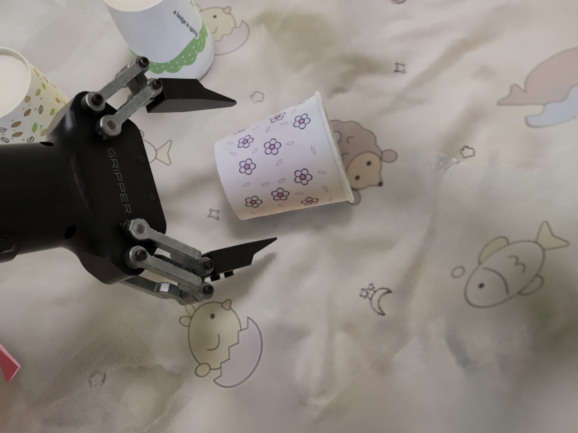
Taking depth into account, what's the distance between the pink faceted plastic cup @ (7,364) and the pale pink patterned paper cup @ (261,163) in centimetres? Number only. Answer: 20.3
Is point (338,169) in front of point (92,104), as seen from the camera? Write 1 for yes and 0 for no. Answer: 0
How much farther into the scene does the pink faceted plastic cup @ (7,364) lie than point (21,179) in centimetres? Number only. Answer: 13.0
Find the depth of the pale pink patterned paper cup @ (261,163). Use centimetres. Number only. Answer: 35.1
